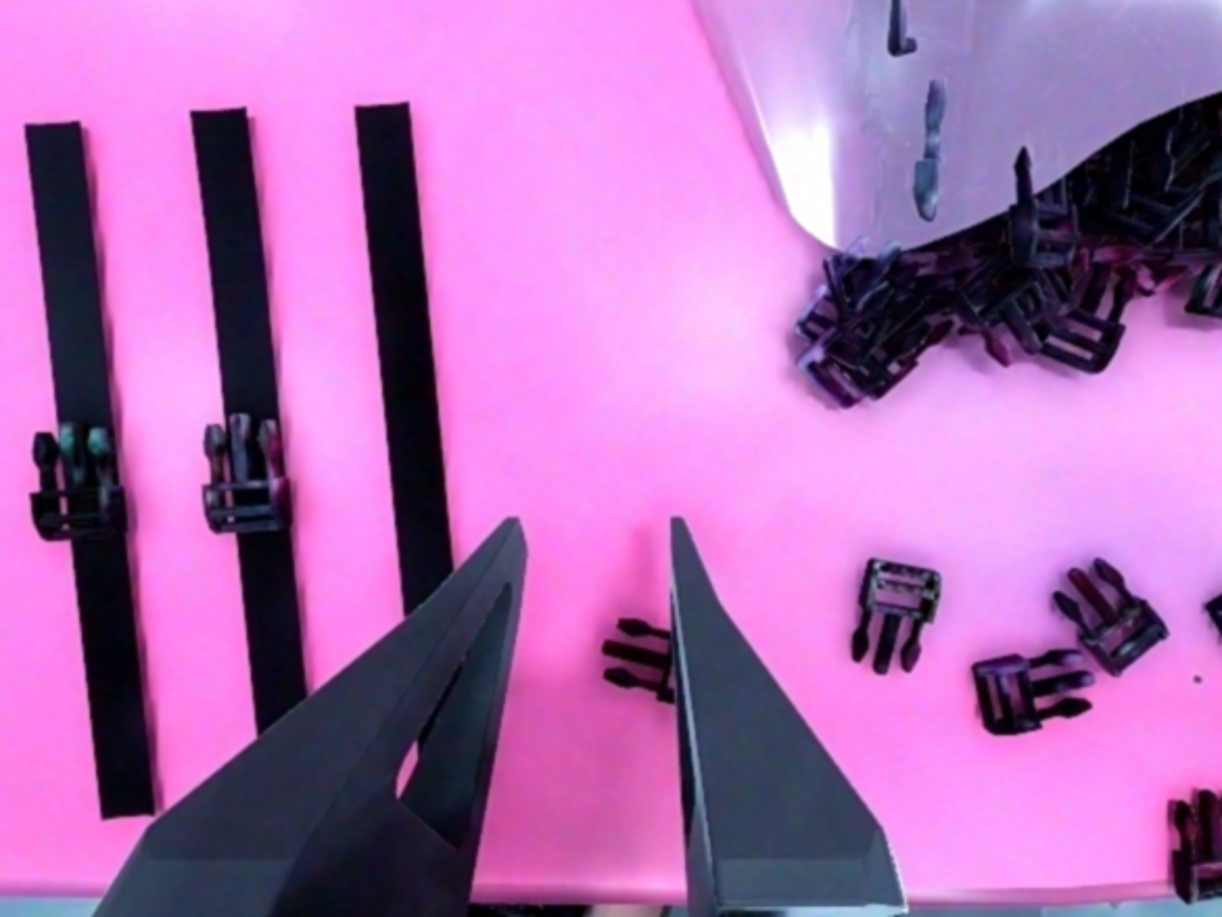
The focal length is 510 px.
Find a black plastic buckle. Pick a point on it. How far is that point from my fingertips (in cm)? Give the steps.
Where the fingertips would meet: pixel (595, 534), depth ≈ 12.7 cm
Black plastic buckle: pixel (888, 642), depth ≈ 16.0 cm
Forward = object depth - fingertip depth = 16.0 - 12.7 = 3.3 cm
Right of the fingertips ≈ 8.7 cm
Down from the fingertips ≈ 4.1 cm
Straight-line distance = √(forward² + right² + down²) = √(3.3² + 8.7² + 4.1²) = 10.2 cm
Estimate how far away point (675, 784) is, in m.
0.165
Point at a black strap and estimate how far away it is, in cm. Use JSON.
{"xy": [425, 485], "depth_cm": 15.8}
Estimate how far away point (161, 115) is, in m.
0.156
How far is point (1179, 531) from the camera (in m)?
0.165
